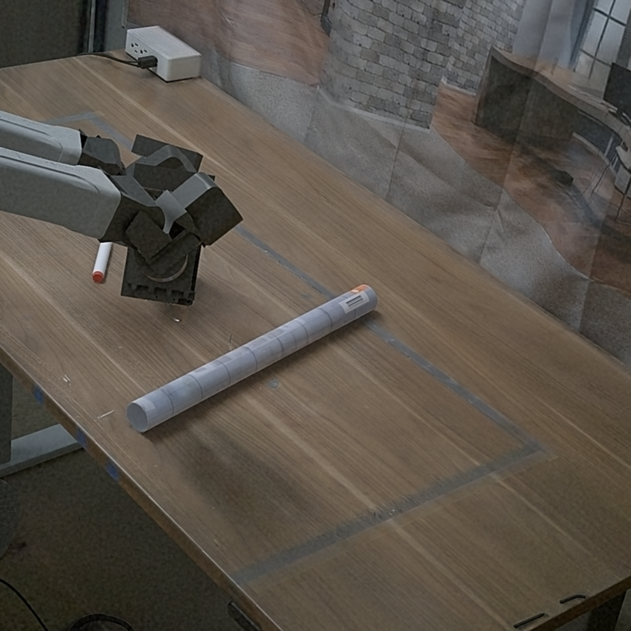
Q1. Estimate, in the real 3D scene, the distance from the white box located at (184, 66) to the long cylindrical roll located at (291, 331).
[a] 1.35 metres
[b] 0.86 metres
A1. b

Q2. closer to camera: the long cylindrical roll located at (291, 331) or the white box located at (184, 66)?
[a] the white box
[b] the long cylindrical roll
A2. b

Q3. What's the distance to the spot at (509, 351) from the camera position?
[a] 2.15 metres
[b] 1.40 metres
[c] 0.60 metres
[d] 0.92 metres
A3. a

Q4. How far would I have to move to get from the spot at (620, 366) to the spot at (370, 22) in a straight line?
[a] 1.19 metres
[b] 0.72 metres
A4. b

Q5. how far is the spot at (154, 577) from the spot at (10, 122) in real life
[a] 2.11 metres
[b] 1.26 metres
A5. b

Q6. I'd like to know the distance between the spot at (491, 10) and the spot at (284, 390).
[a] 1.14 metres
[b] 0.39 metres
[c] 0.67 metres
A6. c

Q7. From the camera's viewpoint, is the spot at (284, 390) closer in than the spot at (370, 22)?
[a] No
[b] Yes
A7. b

